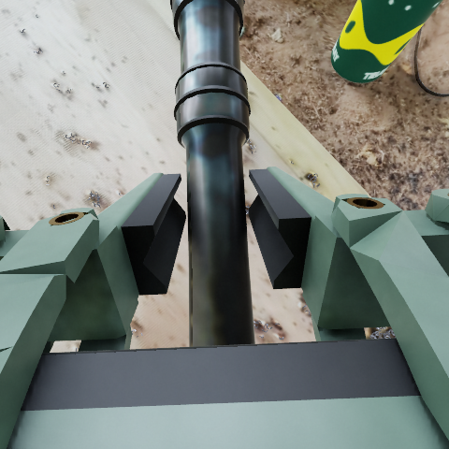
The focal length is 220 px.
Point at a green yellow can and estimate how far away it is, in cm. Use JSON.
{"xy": [368, 56], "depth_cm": 59.0}
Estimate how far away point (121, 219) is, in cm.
5.4
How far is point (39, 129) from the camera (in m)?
0.180
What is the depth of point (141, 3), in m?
0.203
